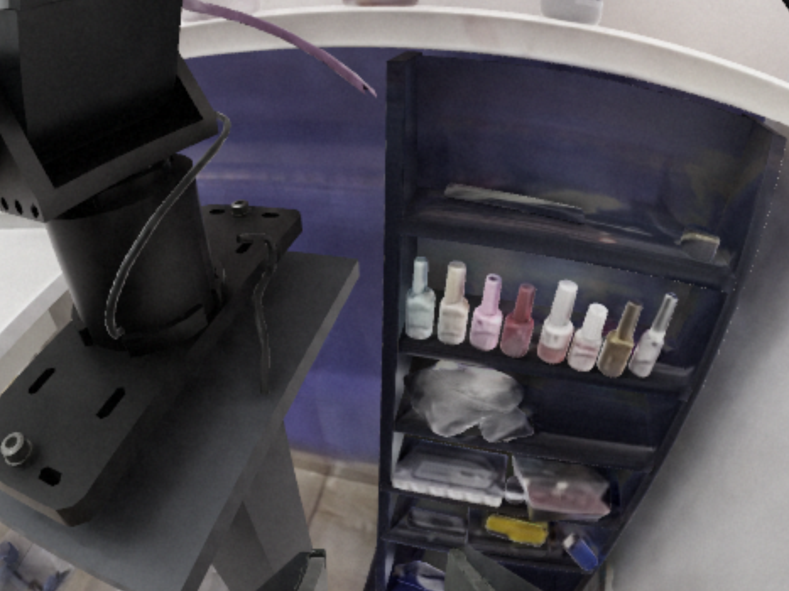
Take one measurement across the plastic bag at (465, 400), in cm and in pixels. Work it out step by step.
Actual size: about 11.7 cm
Edges: (409, 394), (518, 407)
Size in the image = sqrt((518 - 409)^2 + (407 - 394)^2) = 110 px
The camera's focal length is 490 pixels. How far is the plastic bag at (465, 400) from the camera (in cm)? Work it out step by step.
Distance = focal length * actual size / size in the image = 490 * 11.7 / 110 = 52.1 cm
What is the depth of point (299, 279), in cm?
26.7
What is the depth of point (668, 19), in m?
0.365
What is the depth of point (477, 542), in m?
0.591
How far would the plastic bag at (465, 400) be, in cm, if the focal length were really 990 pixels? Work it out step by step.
Distance = focal length * actual size / size in the image = 990 * 11.7 / 110 = 105.3 cm
